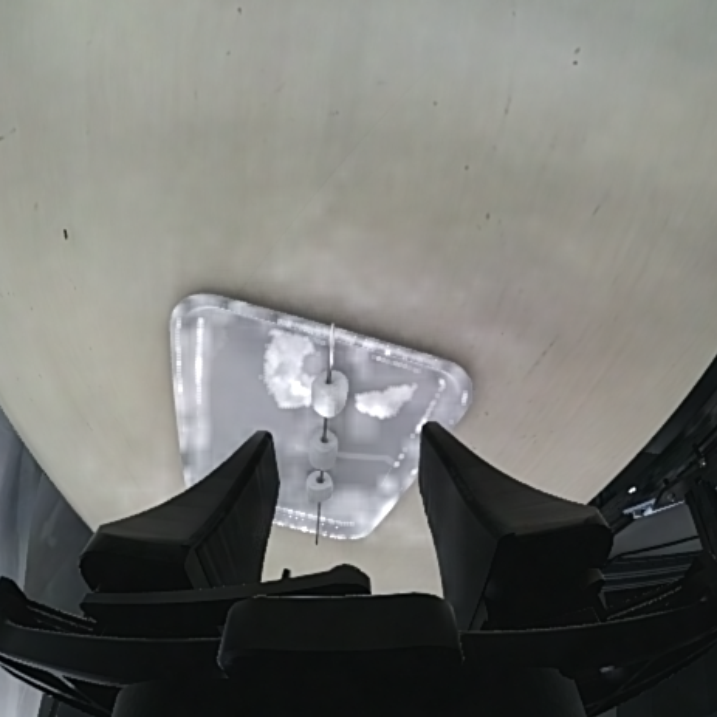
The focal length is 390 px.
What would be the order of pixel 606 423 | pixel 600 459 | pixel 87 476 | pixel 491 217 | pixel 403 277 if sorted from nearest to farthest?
pixel 491 217 < pixel 403 277 < pixel 606 423 < pixel 600 459 < pixel 87 476

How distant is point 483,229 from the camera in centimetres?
17.8

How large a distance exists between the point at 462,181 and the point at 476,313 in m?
0.075

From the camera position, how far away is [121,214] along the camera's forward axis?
0.182 metres

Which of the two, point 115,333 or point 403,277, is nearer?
point 403,277

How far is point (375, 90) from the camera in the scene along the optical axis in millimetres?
140

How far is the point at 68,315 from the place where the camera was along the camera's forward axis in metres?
0.233

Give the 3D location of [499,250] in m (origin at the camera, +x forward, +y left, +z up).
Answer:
(0.184, -0.072, 0.055)

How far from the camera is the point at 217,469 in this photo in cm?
9.0

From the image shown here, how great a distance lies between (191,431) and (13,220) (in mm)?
219

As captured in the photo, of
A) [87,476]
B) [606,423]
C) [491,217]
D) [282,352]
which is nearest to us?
[491,217]

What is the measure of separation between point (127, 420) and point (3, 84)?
29.6 centimetres

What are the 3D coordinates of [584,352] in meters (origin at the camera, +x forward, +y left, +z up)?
(0.218, -0.145, 0.004)

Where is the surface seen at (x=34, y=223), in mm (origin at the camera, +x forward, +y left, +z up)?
(184, 217, 93)

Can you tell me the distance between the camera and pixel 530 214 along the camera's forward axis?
169mm

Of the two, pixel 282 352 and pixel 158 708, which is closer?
pixel 158 708

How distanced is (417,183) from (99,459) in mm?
432

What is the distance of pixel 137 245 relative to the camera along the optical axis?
195 millimetres

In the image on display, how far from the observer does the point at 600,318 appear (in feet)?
0.659

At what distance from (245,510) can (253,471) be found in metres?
0.011

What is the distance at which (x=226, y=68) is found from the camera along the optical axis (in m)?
0.134

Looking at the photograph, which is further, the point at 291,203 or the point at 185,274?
the point at 185,274

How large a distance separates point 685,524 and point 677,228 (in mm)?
531
